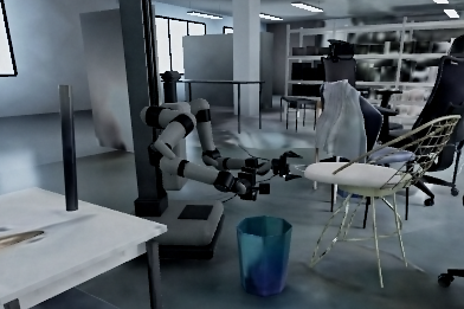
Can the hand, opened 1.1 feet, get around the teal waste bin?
yes
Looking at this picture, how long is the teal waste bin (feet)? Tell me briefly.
Approximately 1.2 feet.
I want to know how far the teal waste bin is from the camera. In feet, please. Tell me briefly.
That's 5.0 feet.
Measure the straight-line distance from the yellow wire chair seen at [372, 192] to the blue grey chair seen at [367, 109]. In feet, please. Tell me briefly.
roughly 2.1 feet
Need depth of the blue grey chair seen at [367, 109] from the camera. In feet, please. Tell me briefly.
Approximately 6.6 feet.
